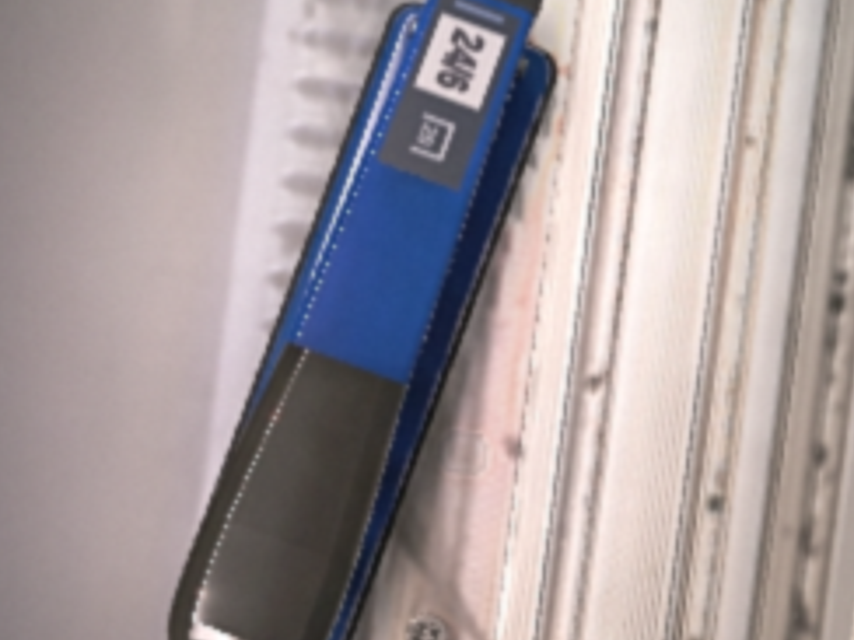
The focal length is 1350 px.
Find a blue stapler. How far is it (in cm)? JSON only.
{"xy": [407, 278], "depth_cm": 25.7}
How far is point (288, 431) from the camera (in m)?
0.245
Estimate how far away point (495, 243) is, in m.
0.301
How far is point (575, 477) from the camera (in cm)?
31.3
